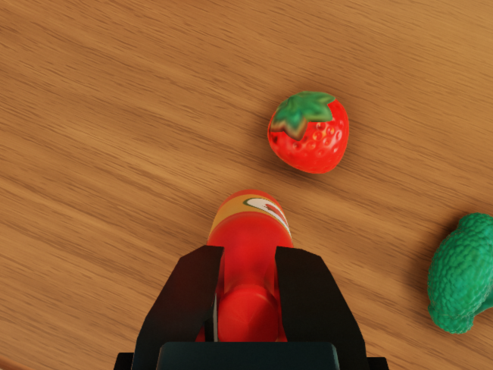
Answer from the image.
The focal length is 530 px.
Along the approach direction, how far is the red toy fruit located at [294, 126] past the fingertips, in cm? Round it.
approximately 9 cm
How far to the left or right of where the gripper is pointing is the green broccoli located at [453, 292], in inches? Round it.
right: 4 in
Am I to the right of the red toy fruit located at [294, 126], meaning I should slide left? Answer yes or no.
no
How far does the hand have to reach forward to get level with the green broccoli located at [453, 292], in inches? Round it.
approximately 3 in
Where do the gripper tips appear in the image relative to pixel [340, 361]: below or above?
above
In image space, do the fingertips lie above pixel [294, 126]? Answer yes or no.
no
